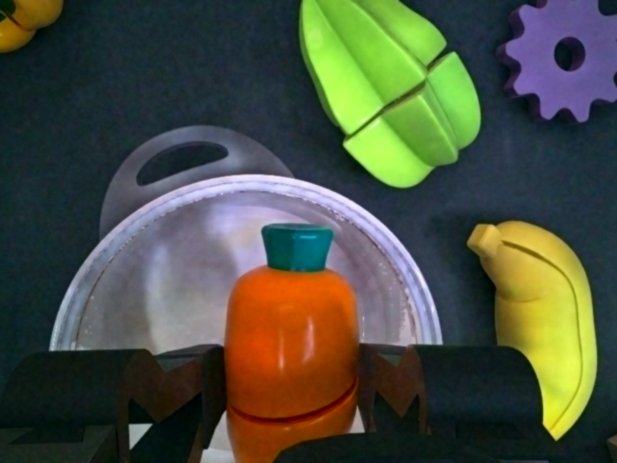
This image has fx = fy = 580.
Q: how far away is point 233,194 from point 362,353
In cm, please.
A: 8.4
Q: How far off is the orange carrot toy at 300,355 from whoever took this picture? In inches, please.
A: 5.6
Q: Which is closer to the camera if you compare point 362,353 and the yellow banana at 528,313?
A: point 362,353
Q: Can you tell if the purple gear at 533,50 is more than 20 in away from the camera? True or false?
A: False.
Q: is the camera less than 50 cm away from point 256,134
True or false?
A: True.
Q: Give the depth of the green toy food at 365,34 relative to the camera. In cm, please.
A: 18.3
